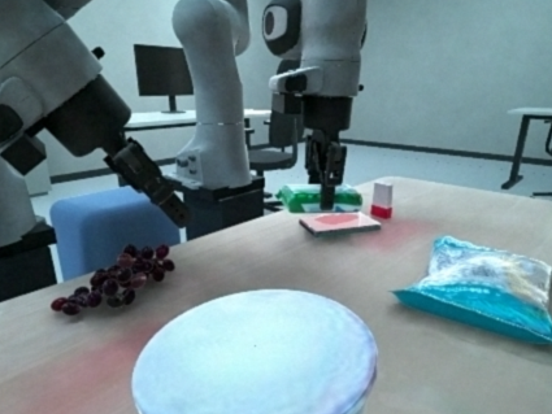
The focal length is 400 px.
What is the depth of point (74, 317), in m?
0.440
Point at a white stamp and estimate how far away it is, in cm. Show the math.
Position in the image: (381, 192)
Edge pixels: (380, 217), (385, 183)
Apparent size = √((385 − 380)² + (217 − 183)²) = 34 px
True size ≈ 6.7 cm
Depth = focal length × true size ÷ apparent size = 400 × 6.7 ÷ 34 = 78.8 cm
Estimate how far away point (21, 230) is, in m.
0.610
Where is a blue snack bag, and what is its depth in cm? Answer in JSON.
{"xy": [498, 299], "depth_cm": 41.2}
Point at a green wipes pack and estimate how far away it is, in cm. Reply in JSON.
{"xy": [295, 201], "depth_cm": 61.7}
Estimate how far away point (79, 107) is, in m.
0.362
